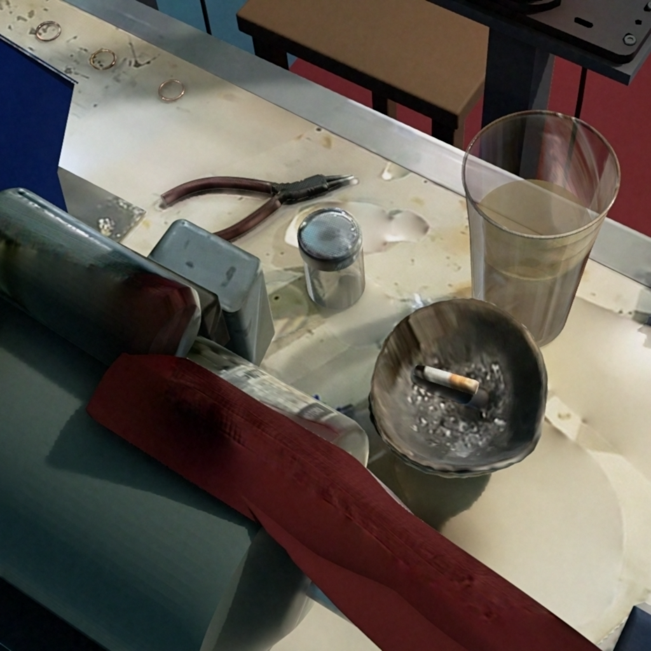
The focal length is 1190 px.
- camera-to-red handled pliers at 269,208 distance: 844 mm
- nearer of the dark red cloth at 325,489 and the ashtray bowl at 501,356: the dark red cloth
- the tall translucent cup at 556,208 z distance from camera: 718 mm
- distance camera to the point at 91,463: 545 mm
- 3D dist the ashtray bowl at 501,356 to the tall translucent cup at 556,208: 96 mm
- range to the point at 292,525: 519 mm
- more distant of the point at 326,563 / the point at 453,378: the point at 453,378
- the point at 377,597 distance from lens: 514 mm
